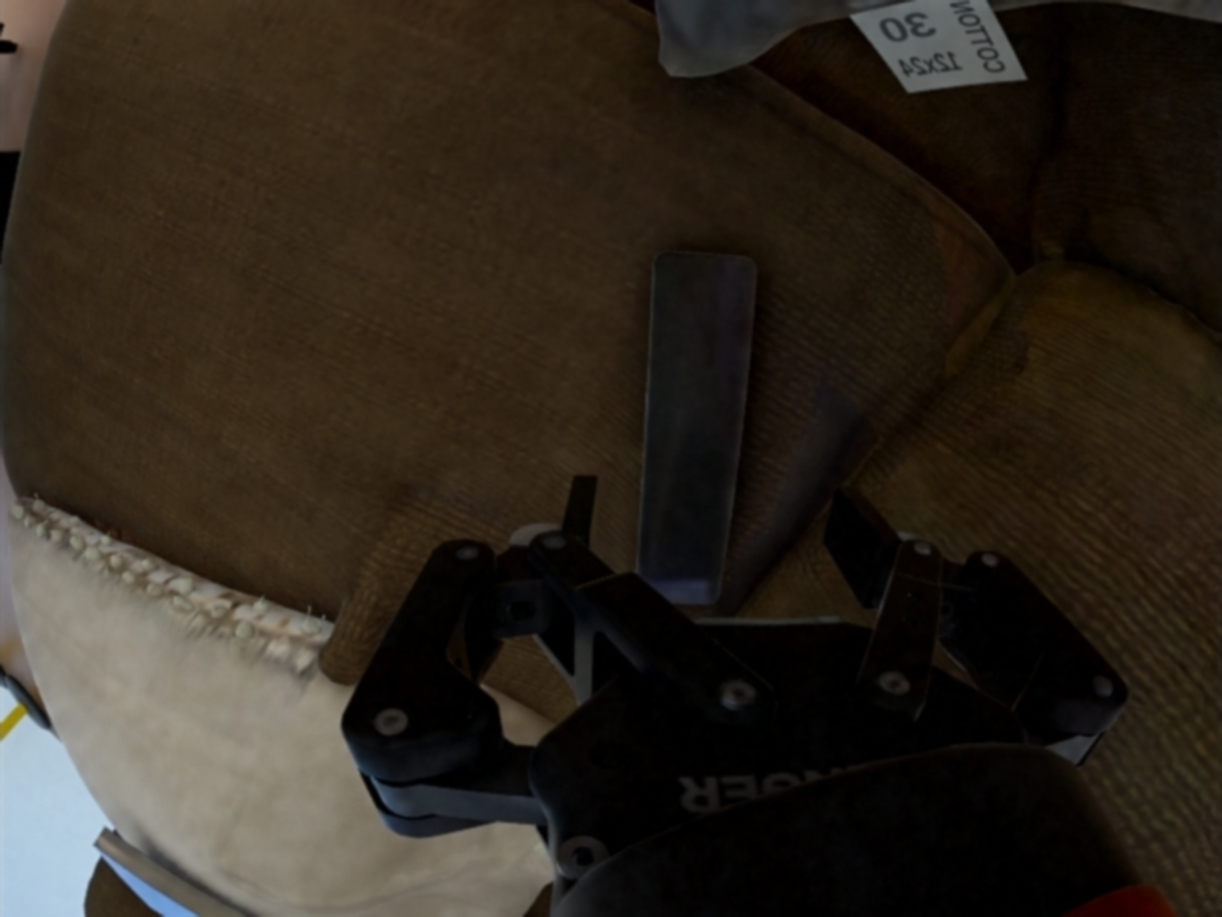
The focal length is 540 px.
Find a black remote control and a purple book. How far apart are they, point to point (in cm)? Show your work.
Black remote control: at (686, 325), depth: about 18.9 cm
Purple book: at (206, 906), depth: about 17.7 cm
Difference across the image: about 41.9 cm
Depth difference = 18.9 - 17.7 = 1.2 cm
Straight-line distance = sqrt(difference across the image^2 + depth difference^2) = sqrt(41.9^2 + 1.2^2) = 41.9 cm
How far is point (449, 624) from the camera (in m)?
0.088
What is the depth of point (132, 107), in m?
0.152
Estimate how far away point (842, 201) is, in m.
0.189
